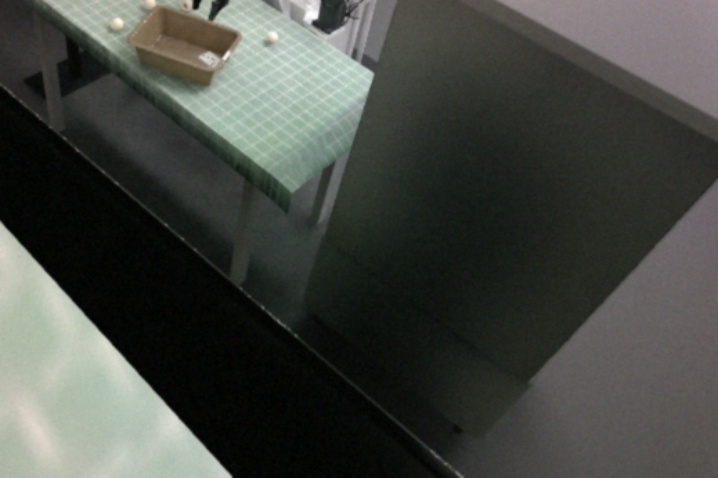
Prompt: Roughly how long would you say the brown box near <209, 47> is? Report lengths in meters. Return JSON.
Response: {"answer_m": 0.31}

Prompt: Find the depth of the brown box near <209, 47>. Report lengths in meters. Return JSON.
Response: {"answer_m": 2.28}

